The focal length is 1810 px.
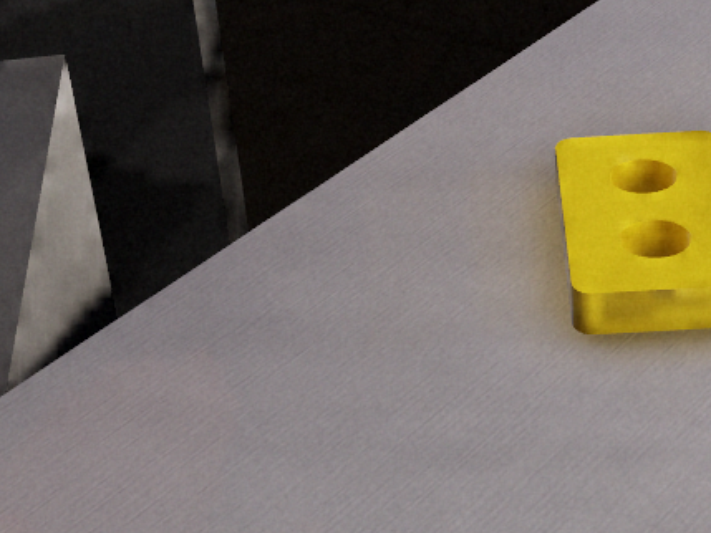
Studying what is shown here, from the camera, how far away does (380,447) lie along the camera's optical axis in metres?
0.266

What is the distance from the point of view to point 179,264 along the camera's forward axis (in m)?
0.848

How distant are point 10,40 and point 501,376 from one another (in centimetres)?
54.4

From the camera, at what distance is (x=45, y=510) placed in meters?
0.261

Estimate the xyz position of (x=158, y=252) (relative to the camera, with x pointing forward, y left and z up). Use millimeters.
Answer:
(844, 92, 7)

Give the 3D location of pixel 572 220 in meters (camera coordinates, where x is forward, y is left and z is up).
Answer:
(0.298, -0.036, 0.008)

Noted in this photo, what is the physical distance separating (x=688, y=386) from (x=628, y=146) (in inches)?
2.37

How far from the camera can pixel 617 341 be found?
11.13 inches

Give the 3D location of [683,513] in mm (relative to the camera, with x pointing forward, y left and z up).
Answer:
(248, -45, -34)

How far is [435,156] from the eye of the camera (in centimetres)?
33.7

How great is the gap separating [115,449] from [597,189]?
0.307 ft

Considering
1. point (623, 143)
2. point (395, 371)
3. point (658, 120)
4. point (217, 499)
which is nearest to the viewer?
point (217, 499)

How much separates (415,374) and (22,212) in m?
0.095

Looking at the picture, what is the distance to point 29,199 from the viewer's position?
341 millimetres

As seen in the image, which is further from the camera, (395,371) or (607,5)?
(607,5)

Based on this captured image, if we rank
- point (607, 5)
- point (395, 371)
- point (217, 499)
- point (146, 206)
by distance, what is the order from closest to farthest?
1. point (217, 499)
2. point (395, 371)
3. point (607, 5)
4. point (146, 206)

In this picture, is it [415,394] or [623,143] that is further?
[623,143]

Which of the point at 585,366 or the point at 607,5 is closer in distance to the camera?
the point at 585,366

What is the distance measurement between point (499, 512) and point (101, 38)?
1.850 ft

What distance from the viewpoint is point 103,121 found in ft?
2.643

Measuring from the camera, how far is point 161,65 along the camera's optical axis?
31.20 inches

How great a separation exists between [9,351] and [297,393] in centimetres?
5.2

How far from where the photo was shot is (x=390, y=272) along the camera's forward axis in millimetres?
305
